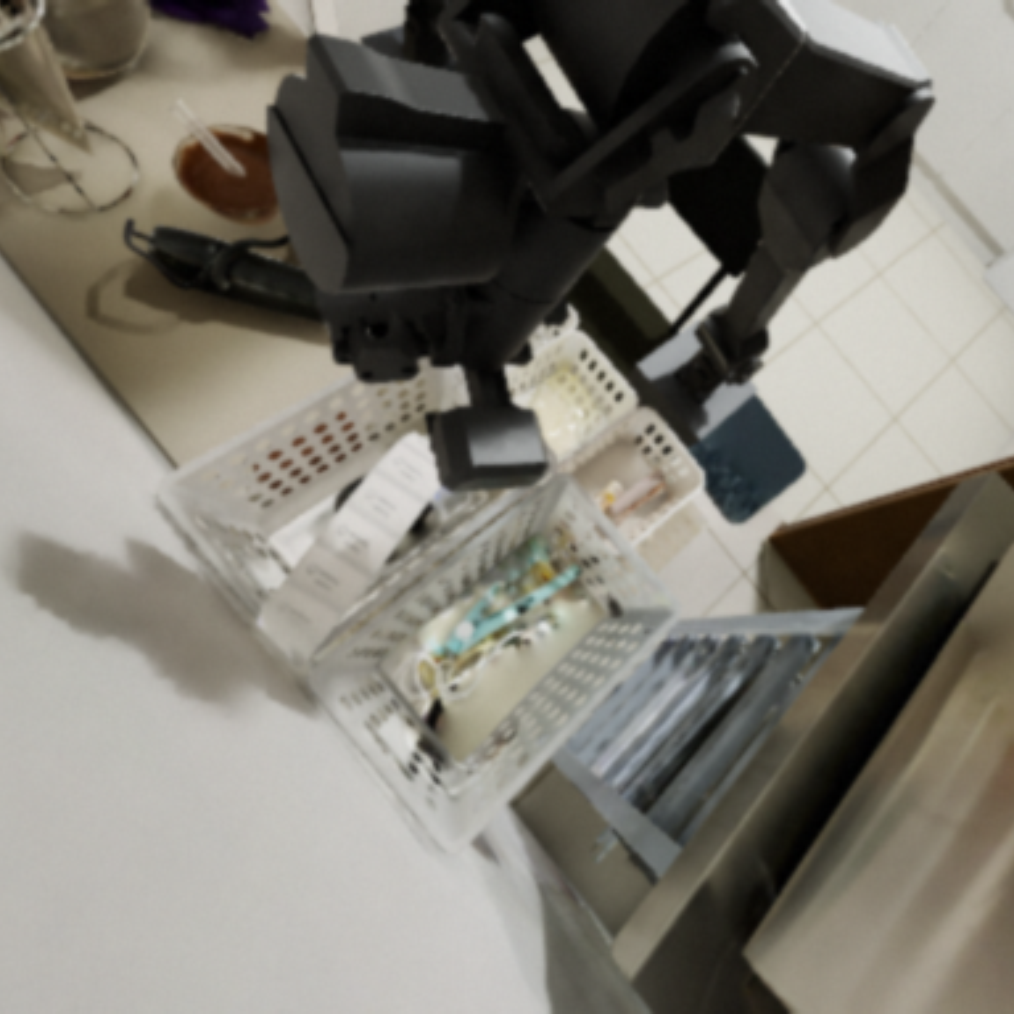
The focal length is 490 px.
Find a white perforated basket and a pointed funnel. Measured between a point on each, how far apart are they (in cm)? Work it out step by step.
White perforated basket: pixel (450, 804), depth ~ 43.6 cm
Pointed funnel: pixel (46, 80), depth ~ 45.5 cm
Difference across the image ~ 76.3 cm
Depth difference = 45.5 - 43.6 = 1.9 cm
Total distance = sqrt(difference across the image**2 + depth difference**2) = sqrt(76.3**2 + 1.9**2) = 76.3 cm
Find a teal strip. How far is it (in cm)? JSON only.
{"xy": [463, 629], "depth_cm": 48.9}
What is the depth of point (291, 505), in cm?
52.7
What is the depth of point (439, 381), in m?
0.554
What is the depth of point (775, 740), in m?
0.459
